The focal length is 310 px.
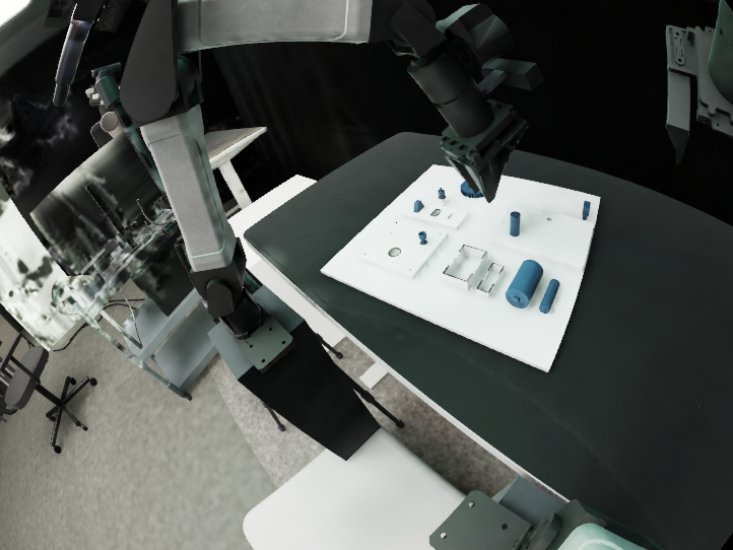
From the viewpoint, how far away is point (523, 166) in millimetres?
612

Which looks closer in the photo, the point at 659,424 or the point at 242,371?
the point at 659,424

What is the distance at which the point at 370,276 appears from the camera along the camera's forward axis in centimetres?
48.8

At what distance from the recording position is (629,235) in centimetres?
39.3

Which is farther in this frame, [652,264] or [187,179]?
[652,264]

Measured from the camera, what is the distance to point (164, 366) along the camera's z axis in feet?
4.51

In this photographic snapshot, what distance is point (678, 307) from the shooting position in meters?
0.28

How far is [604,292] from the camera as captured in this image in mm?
346

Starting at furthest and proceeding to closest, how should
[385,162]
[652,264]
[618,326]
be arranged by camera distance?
[385,162] → [652,264] → [618,326]

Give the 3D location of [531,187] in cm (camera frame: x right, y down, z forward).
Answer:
(32.3, -17.0, 54.1)

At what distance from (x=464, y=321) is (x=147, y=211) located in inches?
55.93

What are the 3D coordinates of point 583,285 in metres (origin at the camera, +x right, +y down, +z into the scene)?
(0.302, 0.015, 0.366)

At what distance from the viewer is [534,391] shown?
0.971 ft

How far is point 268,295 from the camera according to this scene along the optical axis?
0.53 m

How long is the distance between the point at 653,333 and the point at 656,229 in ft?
0.76

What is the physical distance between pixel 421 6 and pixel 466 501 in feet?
1.52

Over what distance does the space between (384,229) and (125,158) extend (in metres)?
1.13
